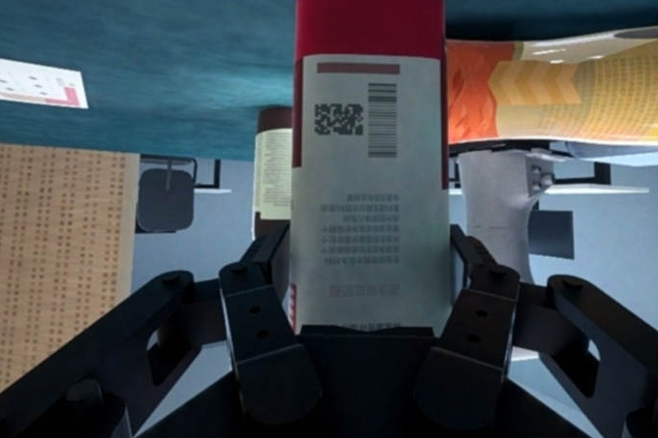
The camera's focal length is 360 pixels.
The horizontal and vertical correction to target the white printed card at 3,86 is 0.333 m to the left and 0.064 m up.
The remaining forward travel before the fingers are even with the white printed card at 3,86 is 0.188 m.
